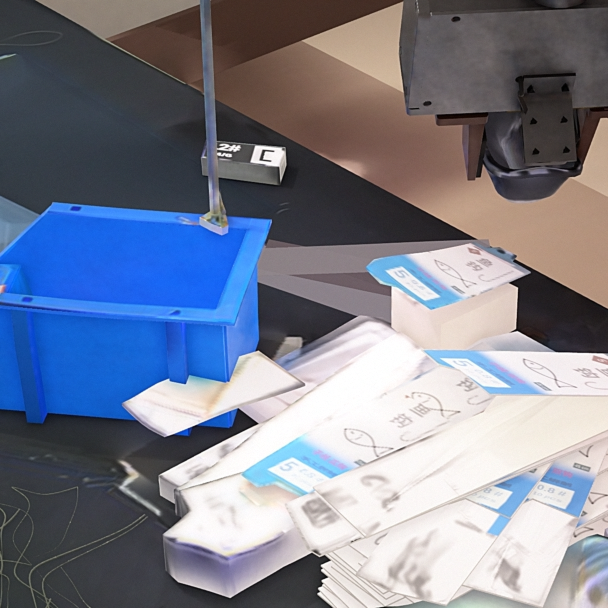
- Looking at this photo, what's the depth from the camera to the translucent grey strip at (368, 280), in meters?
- Approx. 1.42 meters
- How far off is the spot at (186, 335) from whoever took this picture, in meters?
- Approx. 1.25 meters
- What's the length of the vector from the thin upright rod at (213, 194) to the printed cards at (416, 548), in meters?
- Approx. 0.30 meters
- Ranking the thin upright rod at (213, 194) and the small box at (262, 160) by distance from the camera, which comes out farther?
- The small box
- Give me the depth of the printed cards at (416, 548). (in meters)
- Approx. 1.12 meters
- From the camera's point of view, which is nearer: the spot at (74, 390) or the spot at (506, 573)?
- The spot at (506, 573)
